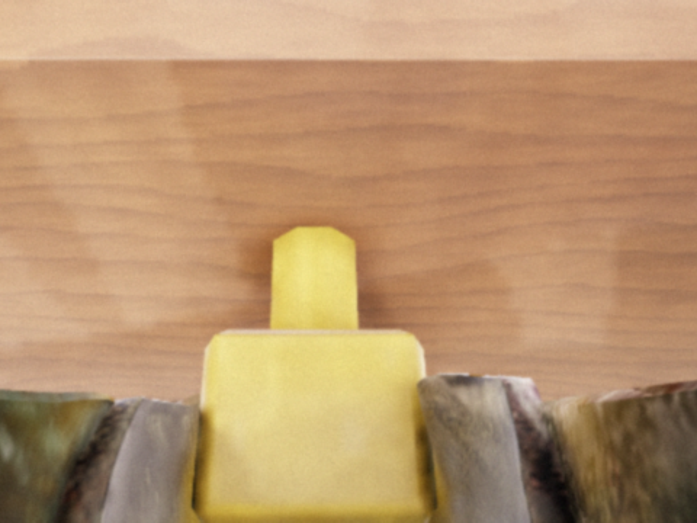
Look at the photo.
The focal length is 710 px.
The distance from the camera to point (488,148) comes out to 6.7 cm.
Measured in 3D, the distance from point (84,176) to point (151,3) is 1.8 cm.
Point (84,176) lies at roughly 6.8 cm from the camera.
For point (362,230) versus point (47,54), closer to the camera is point (47,54).
